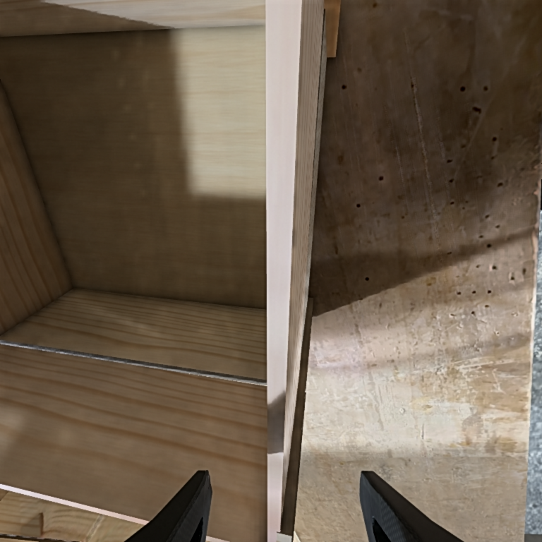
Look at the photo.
[request] Which is closer to where the photo was taken from, pixel (x=389, y=519) or pixel (x=82, y=276)?
[reply] Pixel (x=389, y=519)
[request] Any idea how far pixel (x=389, y=519) is from pixel (x=14, y=33), in centimeters?
[reply] 43.8 cm
[request] Work out how far pixel (x=442, y=125) is from the camera's viewpoint. In centimeters, please.
[reply] 24.5 cm
